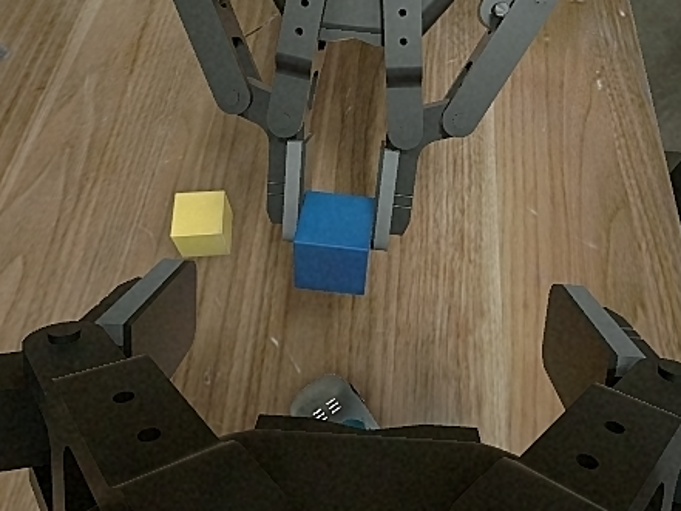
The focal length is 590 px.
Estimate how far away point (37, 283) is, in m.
0.309
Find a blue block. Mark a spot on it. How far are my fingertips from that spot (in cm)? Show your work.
Where the fingertips would meet: pixel (372, 299), depth: about 14.9 cm
Blue block: pixel (342, 233), depth: about 19.8 cm
Ahead = object depth - fingertip depth = 19.8 - 14.9 = 4.9 cm
Right of the fingertips: about -1.1 cm
Down from the fingertips: about -1.1 cm
Distance = sqrt(ahead^2 + right^2 + down^2) = sqrt(4.9^2 + (-1.1)^2 + (-1.1)^2) = 5.1 cm
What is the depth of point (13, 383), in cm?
9.1
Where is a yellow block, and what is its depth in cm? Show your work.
Position in the image: (192, 233)
Edge pixels: (199, 191), (203, 256)
Apparent size = sqrt((203 - 199)^2 + (256 - 191)^2) = 65 px
Physical size: about 3.5 cm
Depth = focal length * physical size / apparent size = 590 * 3.5 / 65 = 31.8 cm
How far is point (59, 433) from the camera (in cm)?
7.5
